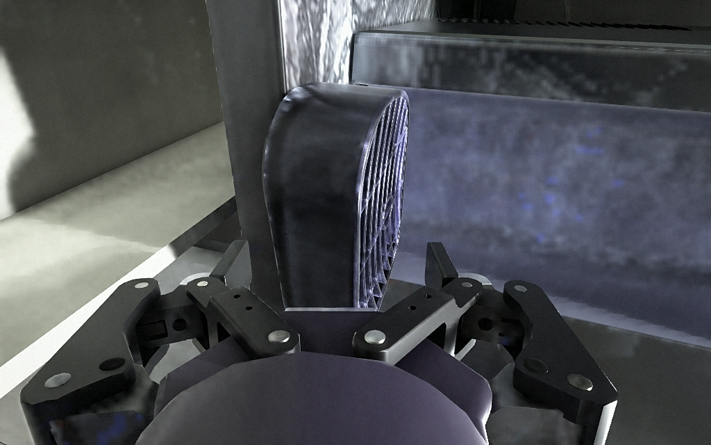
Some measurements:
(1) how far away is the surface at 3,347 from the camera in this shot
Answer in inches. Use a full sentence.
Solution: The surface at 3,347 lies at roughly 6.2 in from the camera.
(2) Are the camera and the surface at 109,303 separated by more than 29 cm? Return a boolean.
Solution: false
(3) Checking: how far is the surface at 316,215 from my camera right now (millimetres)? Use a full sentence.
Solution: From the viewpoint of this photo, the surface at 316,215 is 169 mm away.
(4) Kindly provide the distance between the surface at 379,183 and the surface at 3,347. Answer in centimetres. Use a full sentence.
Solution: The surface at 379,183 and the surface at 3,347 sit about 17.0 cm from each other.
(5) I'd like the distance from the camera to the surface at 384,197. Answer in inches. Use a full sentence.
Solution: The surface at 384,197 sits 8.4 in from the camera.
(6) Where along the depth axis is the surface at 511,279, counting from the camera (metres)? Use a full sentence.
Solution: The surface at 511,279 appears at a camera distance of 0.297 m.
